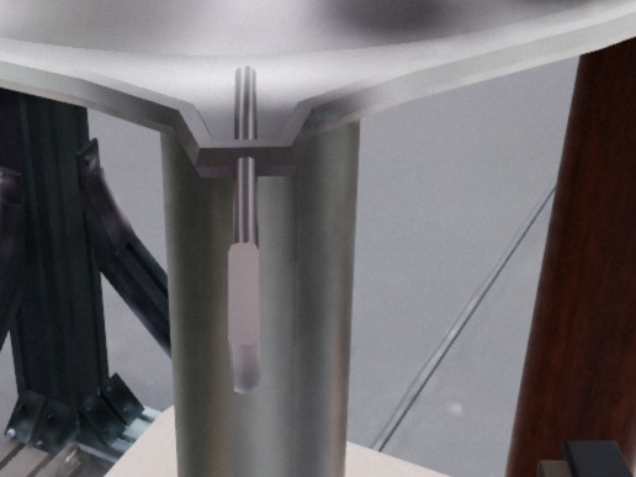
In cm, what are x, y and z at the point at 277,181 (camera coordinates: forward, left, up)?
(11.8, 0.4, 0.5)

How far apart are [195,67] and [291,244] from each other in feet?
0.153

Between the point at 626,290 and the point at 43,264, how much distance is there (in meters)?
1.352

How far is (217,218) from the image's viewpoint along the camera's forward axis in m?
0.121

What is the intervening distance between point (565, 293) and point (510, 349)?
1.630 m

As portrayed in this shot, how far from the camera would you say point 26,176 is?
4.585 feet

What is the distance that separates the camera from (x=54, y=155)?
4.589 feet

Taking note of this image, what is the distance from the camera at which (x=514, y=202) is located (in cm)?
207.5

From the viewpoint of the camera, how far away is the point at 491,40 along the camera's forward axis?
0.264 ft

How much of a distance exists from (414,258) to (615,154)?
5.892 feet

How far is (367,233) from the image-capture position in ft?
6.538

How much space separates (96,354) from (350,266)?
1.488 m

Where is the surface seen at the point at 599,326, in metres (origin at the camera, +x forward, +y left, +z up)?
(0.161, -0.033, -0.010)

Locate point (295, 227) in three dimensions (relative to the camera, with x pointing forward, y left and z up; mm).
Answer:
(121, 2, 1)

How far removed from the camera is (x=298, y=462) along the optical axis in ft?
0.452

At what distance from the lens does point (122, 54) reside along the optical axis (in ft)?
0.258

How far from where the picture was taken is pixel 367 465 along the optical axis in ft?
2.133
